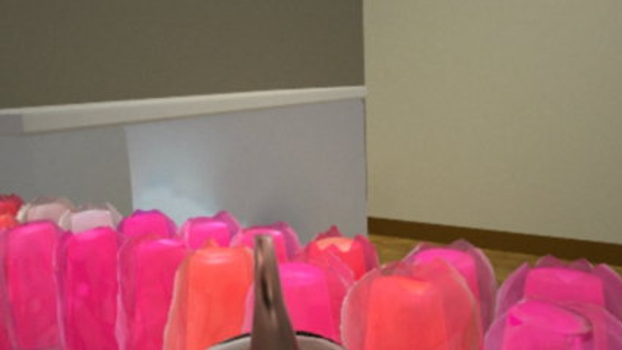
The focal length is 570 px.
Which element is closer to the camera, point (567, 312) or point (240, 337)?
point (240, 337)

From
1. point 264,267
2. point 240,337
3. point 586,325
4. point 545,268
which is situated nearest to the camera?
point 264,267

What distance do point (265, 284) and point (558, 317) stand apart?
0.274 meters

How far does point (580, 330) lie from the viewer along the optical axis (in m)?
0.323

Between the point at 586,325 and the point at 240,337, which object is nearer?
the point at 240,337

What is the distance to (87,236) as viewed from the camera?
1.796 feet

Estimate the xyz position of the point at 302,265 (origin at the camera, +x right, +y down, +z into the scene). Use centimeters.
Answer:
(-0.8, 7.1, 44.6)

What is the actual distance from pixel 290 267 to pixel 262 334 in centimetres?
32.9

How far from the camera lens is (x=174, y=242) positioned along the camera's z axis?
1.741 feet

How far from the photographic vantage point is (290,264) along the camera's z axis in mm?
448

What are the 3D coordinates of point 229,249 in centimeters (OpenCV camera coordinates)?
(-7.1, 6.5, 48.7)

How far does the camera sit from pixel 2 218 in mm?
635

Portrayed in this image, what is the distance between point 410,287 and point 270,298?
28.6 centimetres

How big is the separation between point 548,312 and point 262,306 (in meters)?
0.276

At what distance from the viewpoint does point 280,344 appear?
0.116 meters

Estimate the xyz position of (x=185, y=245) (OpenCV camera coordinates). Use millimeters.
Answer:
(-116, 65, 518)

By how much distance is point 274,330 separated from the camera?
4.57 inches

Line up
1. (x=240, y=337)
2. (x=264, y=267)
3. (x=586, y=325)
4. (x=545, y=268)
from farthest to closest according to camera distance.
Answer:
(x=545, y=268) → (x=586, y=325) → (x=240, y=337) → (x=264, y=267)

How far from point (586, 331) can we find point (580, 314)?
0.026 m

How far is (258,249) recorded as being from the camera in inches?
4.57

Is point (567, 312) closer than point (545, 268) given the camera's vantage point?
Yes

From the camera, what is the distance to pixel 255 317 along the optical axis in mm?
118

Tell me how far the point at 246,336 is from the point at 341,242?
0.371 metres
